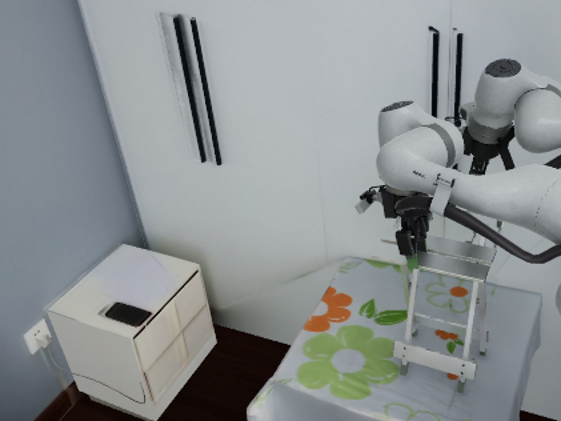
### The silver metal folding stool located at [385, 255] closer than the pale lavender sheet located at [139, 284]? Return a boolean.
True

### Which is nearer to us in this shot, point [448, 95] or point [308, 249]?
Point [448, 95].

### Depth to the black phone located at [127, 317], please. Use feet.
6.8 feet.

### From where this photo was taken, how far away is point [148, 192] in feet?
7.9 feet.

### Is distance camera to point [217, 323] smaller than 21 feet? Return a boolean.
True

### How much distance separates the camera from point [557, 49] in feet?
4.7 feet.

